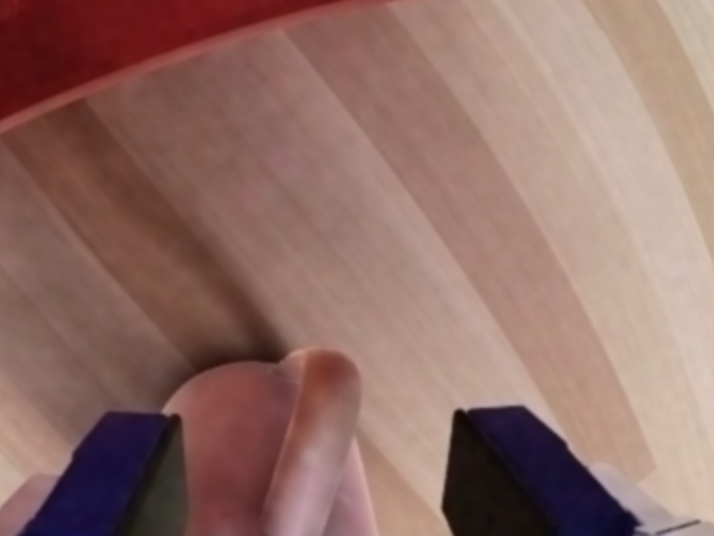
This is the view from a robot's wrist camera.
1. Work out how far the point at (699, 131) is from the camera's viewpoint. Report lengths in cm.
Around 20 cm.
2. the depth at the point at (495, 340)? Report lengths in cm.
It's 21 cm away.
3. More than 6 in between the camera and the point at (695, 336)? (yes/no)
Yes.
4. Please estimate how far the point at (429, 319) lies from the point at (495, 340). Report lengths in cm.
I'd say 3 cm.
